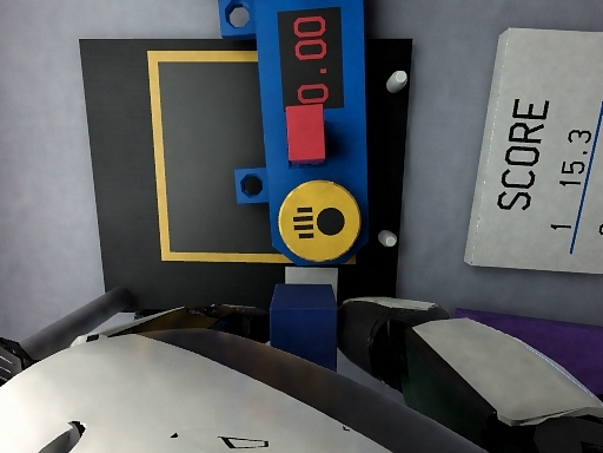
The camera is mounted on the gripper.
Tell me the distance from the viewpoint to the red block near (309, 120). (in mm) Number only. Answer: 109
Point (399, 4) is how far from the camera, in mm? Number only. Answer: 149
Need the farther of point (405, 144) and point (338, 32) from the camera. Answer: point (405, 144)
